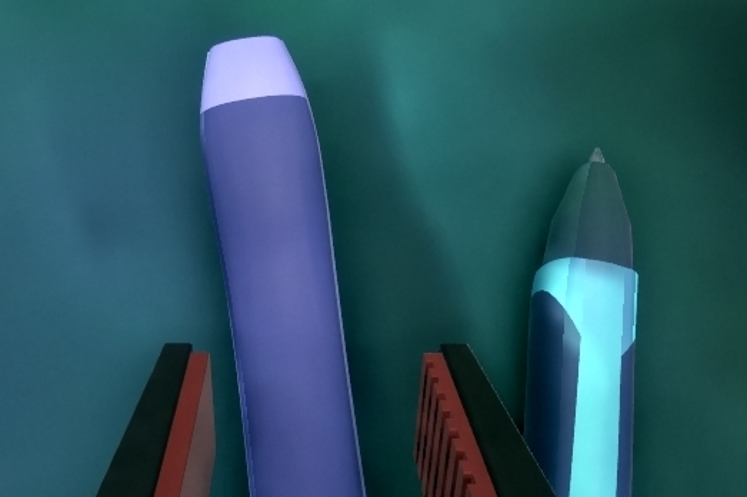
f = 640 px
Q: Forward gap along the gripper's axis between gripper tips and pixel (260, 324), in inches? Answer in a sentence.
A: Pixel (260, 324) lies ahead of the gripper tips, along the gripper axis, by 0.7 inches.
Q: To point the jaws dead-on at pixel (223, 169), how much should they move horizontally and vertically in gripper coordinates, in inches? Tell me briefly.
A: Go 0.7 inches left and 1.3 inches up.
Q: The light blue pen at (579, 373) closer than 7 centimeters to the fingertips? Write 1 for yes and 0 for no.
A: 1
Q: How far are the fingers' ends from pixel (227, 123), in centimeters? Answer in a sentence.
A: The Euclidean distance from the gripper fingertips to pixel (227, 123) is 5.4 centimeters.
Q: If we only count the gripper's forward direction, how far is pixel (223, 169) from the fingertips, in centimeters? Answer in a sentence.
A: Moving straight along its axis, the tool tip reaches the level of pixel (223, 169) after 2.9 centimeters.
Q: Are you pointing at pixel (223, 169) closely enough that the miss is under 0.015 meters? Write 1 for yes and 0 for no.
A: 0
